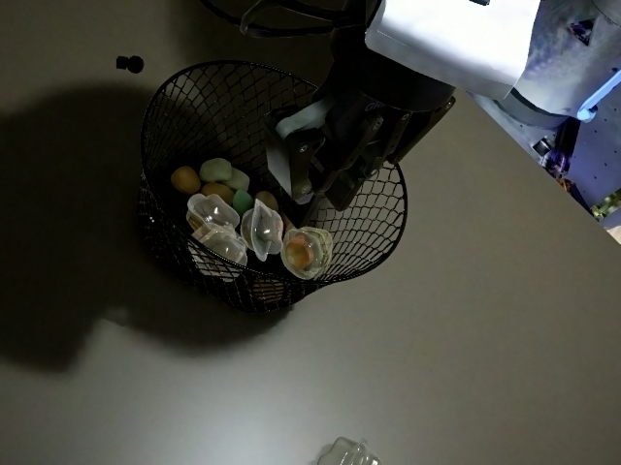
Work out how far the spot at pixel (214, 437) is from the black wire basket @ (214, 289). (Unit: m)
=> ~0.111m
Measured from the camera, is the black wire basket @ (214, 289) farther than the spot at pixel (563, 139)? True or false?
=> False
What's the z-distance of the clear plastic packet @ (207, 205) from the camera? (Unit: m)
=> ~0.542m
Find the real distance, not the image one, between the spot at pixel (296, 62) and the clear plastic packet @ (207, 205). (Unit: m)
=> ~0.227m
